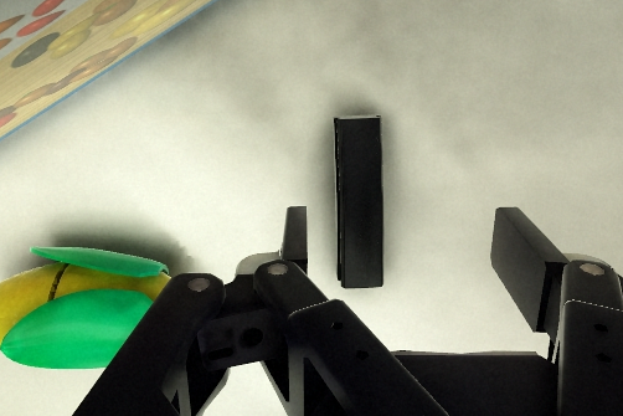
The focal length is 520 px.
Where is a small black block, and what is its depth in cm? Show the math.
Location: (360, 215)
Endpoints: (357, 115), (361, 288)
Apparent size = √((361 − 357)² + (288 − 115)²) = 173 px
Actual size ≈ 6.8 cm
Depth = focal length × actual size / apparent size = 520 × 6.8 / 173 = 20.4 cm
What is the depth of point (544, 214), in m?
0.218
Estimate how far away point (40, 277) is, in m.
0.198
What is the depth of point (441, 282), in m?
0.224
